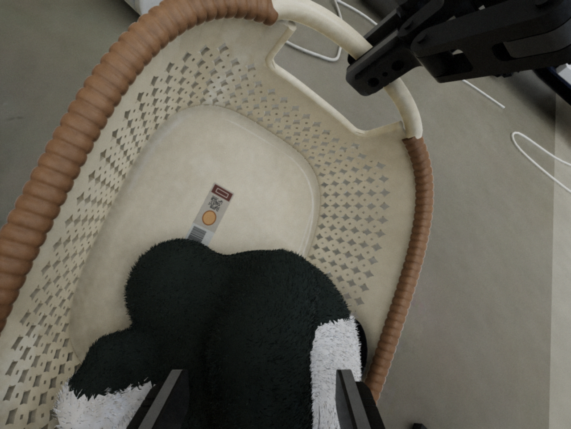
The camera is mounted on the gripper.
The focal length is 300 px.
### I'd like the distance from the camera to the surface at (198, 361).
About 164 mm.

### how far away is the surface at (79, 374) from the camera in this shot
About 158 mm.

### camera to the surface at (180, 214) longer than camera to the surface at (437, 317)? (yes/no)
No.

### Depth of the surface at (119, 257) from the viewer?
About 226 mm.

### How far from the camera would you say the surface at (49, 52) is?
About 373 mm.

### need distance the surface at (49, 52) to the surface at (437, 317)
About 617 mm.

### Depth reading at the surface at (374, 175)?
About 258 mm.

